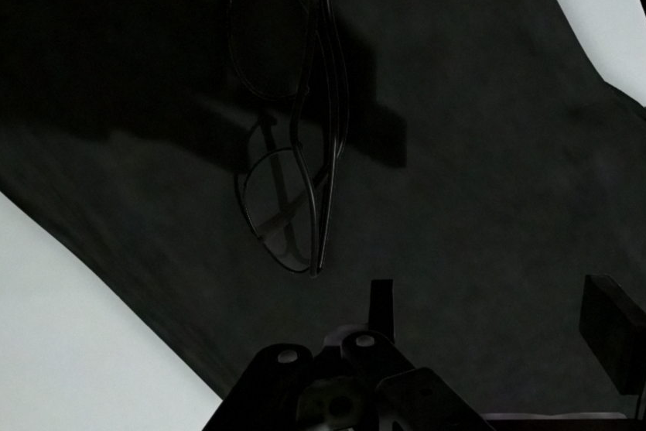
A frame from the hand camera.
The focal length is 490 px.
Measured at the fingertips, my distance to the eyeglasses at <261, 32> is 13 cm.
Measured at the fingertips, my distance to the spot at <622, 133> is 12 cm.
Measured at the fingertips, my distance to the spot at <488, 159> is 8 cm.
Measured at the fingertips, my distance to the spot at <381, 121> is 10 cm.
